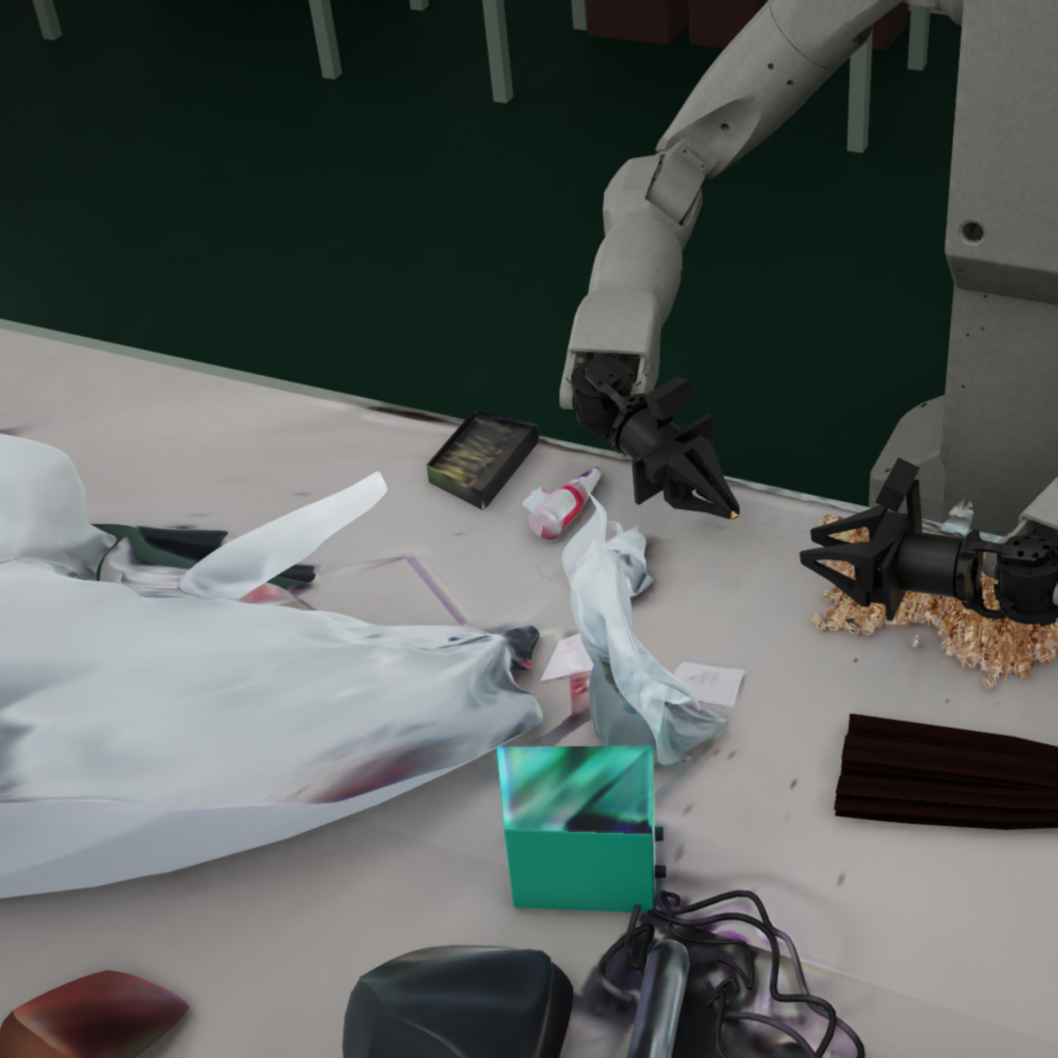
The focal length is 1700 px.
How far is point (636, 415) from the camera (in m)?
1.788
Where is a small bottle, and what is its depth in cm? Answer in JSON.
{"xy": [565, 499], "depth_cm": 185.5}
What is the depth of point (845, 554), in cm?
159.6
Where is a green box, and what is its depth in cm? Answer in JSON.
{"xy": [553, 835], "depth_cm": 141.1}
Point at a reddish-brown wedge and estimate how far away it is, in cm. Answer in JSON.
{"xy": [44, 1050], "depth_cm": 133.3}
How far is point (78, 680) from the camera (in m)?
1.519
